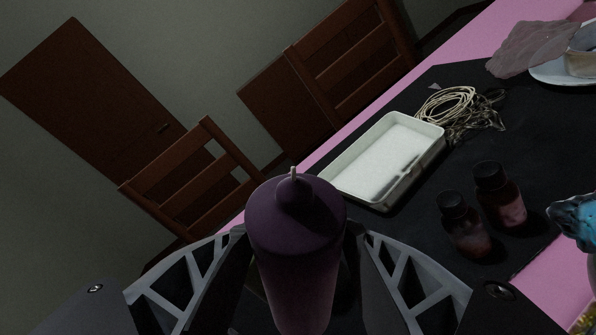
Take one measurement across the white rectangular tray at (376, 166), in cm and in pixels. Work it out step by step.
Real size ≈ 16.1 cm
Edges: (349, 198), (418, 119)
Size in pixels = √((418 - 349)² + (198 - 119)²) = 105 px
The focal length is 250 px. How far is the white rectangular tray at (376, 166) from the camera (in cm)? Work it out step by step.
Depth = focal length × real size / size in pixels = 250 × 16.1 / 105 = 38.3 cm
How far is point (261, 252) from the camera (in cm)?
8.9
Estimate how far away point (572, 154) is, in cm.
23.5
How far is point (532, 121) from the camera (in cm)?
28.7
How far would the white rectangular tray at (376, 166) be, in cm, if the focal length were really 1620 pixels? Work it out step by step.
Depth = focal length × real size / size in pixels = 1620 × 16.1 / 105 = 248.4 cm
